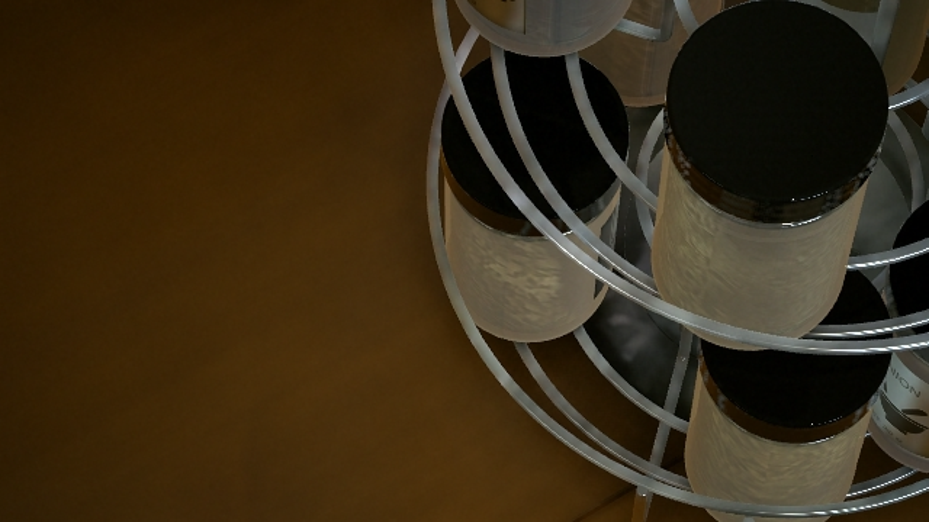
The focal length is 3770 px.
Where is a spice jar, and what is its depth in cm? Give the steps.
Location: (733, 113)
Edge pixels: (665, 138), (866, 189)
Size in pixels = √((866 − 665)² + (189 − 138)²) = 207 px
Real size ≈ 4.2 cm
Depth = focal length × real size ÷ size in pixels = 3770 × 4.2 ÷ 207 = 76.5 cm
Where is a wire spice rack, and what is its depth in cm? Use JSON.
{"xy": [624, 338], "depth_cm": 98.3}
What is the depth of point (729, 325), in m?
0.81
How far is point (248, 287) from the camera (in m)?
0.99
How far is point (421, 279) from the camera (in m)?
1.00
